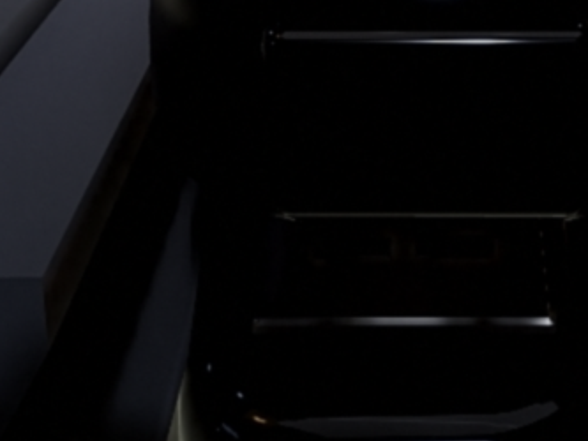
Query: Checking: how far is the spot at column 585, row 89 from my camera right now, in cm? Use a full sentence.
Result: The photo places the spot at column 585, row 89 at a depth of 5.7 cm.
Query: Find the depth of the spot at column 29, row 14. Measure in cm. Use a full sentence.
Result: Seen from the camera, the spot at column 29, row 14 lies at a depth of 8.7 cm.
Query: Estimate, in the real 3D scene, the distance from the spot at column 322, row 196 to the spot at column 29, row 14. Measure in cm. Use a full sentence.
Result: From the spot at column 322, row 196 to the spot at column 29, row 14 it is 3.3 cm.
